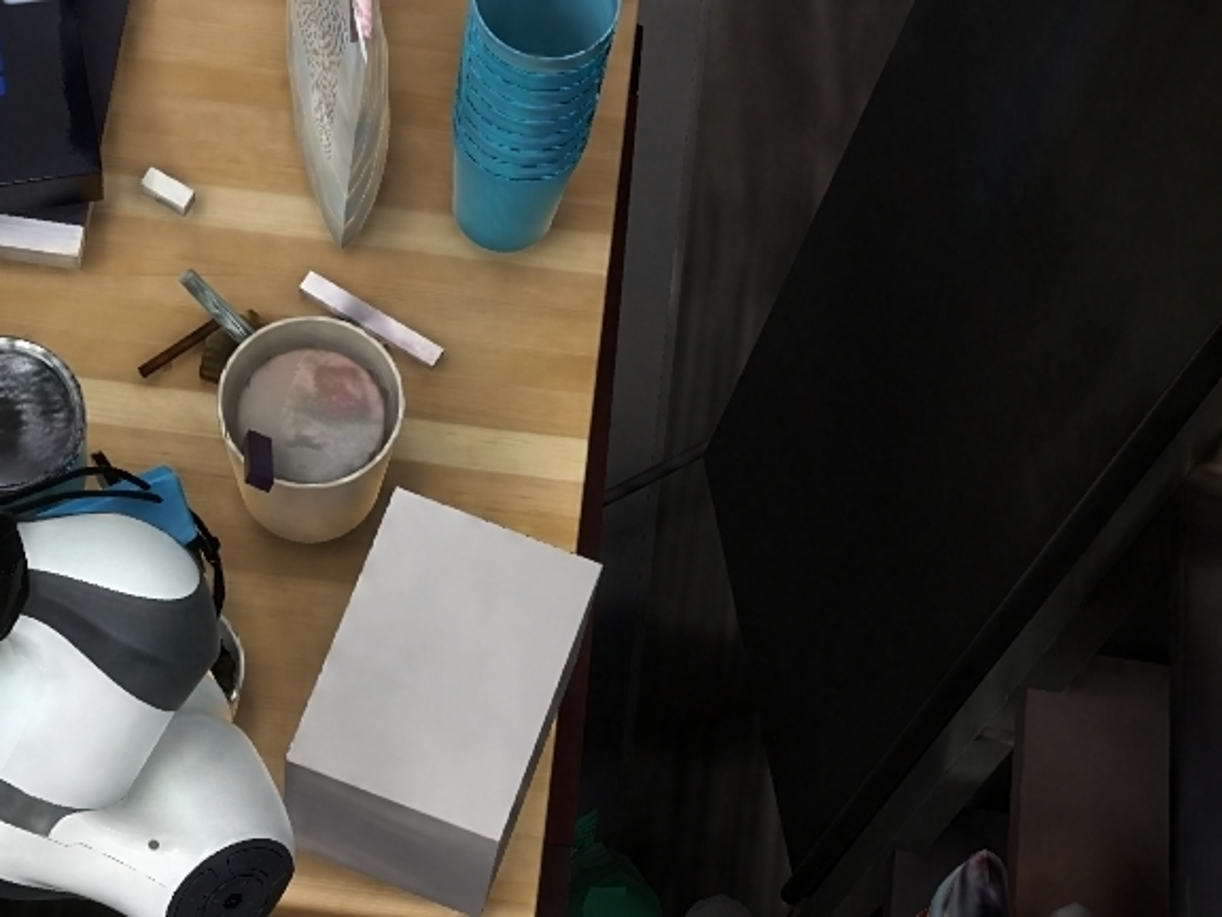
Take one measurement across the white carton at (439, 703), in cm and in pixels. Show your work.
Physical span ~ 11.9 cm
Endpoints: (324, 660), (545, 743)
Span in pixels = sqrt((545 - 324)**2 + (743 - 660)**2) = 236 px
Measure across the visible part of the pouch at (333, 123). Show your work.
Physical span ~ 5.7 cm
Endpoints: (295, 124), (389, 122)
Span in pixels = sqrt((389 - 295)**2 + (124 - 122)**2) = 94 px
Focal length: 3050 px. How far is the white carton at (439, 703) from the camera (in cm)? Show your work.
Distance from the camera = focal length * physical span / span in pixels = 3050 * 11.9 / 236 = 153.8 cm
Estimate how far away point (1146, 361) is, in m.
1.706
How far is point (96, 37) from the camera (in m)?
1.810
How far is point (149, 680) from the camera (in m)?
1.334
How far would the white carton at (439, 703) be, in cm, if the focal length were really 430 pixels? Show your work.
Distance from the camera = focal length * physical span / span in pixels = 430 * 11.9 / 236 = 21.7 cm
